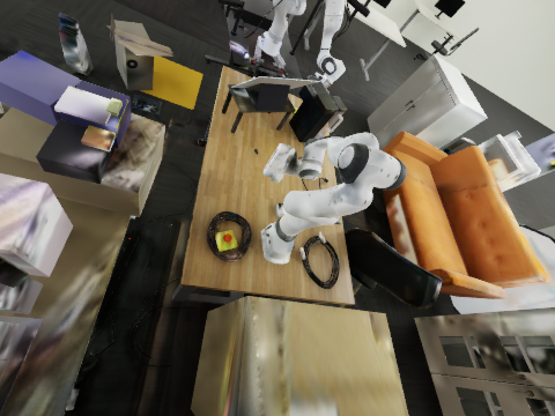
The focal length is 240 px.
In this photo, of the coiled black cable near (x=317, y=282) and the spot at (x=206, y=251), the more distant one is the coiled black cable near (x=317, y=282).
In camera coordinates, the spot at (x=345, y=254) has a depth of 1.46 m.
The z-distance from the camera to the black coffee machine near (x=312, y=117) is 1.59 m.
